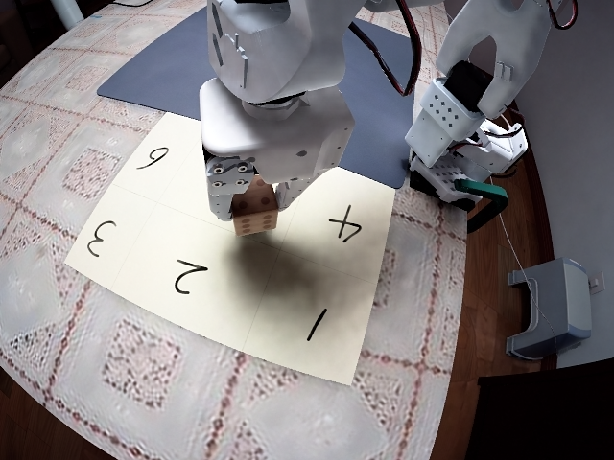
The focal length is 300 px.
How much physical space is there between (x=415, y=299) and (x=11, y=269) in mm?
381

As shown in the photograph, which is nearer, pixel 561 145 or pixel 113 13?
pixel 113 13

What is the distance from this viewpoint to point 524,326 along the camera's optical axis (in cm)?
107.1

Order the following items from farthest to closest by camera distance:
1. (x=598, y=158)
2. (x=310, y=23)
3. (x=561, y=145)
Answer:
(x=561, y=145)
(x=598, y=158)
(x=310, y=23)

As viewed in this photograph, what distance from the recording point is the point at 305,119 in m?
0.115

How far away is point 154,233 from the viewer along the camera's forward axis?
0.732 ft

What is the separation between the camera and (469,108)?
199 millimetres

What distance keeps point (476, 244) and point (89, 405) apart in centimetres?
142.4

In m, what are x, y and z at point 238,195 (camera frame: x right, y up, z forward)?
(-0.043, 0.022, 0.183)

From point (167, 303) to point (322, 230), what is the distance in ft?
0.458

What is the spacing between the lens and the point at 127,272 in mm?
204

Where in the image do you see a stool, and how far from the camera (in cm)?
[571,327], 73.3 cm

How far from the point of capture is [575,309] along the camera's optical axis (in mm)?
768

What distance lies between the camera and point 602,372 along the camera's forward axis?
0.423 metres

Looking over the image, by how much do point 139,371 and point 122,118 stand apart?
0.265 metres

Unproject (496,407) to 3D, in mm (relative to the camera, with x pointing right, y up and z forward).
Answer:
(672, -631, 764)

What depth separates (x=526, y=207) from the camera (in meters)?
1.409

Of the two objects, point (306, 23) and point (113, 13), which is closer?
point (306, 23)
